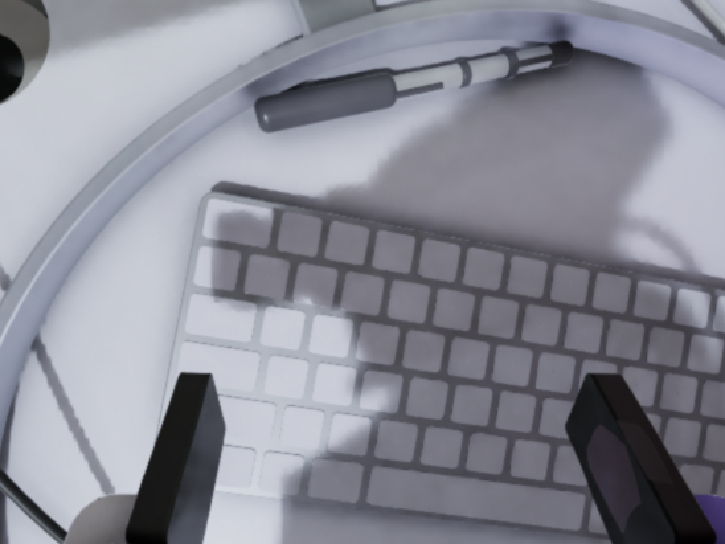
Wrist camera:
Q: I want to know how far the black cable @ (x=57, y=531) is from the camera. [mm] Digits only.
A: 160
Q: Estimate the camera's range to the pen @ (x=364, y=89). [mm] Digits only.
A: 189
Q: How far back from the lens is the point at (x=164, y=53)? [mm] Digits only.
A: 191
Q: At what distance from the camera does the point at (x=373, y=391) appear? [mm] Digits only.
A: 194
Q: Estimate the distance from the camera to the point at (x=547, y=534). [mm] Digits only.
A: 212
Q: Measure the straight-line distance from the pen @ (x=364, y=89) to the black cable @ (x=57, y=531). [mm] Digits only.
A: 190
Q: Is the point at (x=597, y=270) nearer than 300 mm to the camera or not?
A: Yes
